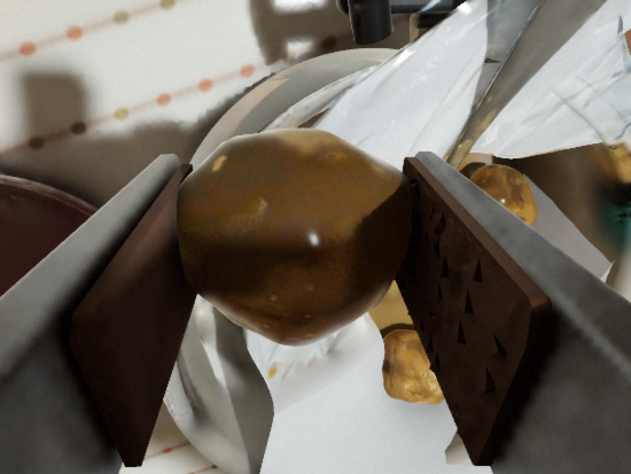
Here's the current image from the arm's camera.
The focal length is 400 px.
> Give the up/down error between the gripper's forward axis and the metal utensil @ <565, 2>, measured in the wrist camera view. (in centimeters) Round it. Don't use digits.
Up by four centimetres
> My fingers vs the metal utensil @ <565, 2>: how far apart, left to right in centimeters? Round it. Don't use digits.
Right by seven centimetres
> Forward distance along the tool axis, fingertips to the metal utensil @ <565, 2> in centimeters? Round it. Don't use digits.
Four centimetres
